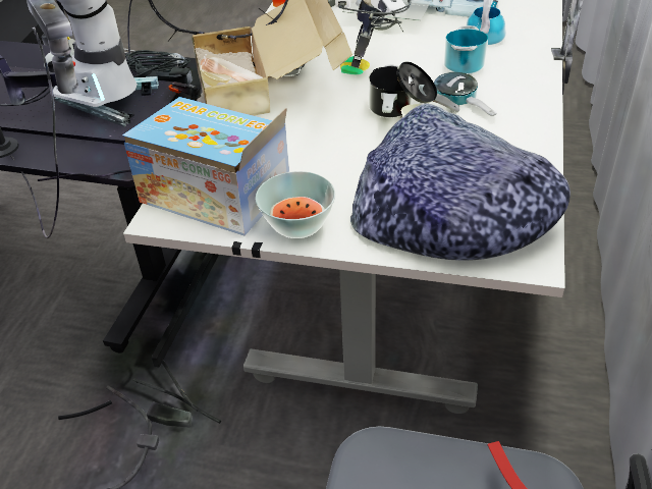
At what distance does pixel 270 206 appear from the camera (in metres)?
1.58

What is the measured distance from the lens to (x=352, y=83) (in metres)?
2.02

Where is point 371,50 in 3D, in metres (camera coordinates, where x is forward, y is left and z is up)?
(2.156, -0.131, 0.561)

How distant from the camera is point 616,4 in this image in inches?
109.61

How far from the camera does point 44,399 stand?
87.84 inches

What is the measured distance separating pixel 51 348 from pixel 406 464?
4.493ft

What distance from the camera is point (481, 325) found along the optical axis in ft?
7.79

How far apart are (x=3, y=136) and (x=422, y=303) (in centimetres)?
135.2

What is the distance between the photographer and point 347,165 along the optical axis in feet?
5.72

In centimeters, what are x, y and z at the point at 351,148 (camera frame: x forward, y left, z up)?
(179.4, -6.2, 23.1)

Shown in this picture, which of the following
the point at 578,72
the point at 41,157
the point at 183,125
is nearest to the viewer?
the point at 183,125

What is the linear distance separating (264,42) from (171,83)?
35.2 centimetres

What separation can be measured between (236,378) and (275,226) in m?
0.89

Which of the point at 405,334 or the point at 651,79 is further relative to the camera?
the point at 405,334

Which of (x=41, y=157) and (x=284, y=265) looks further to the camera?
(x=284, y=265)

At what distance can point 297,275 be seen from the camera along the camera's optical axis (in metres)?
2.58

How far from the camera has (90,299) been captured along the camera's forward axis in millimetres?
2539
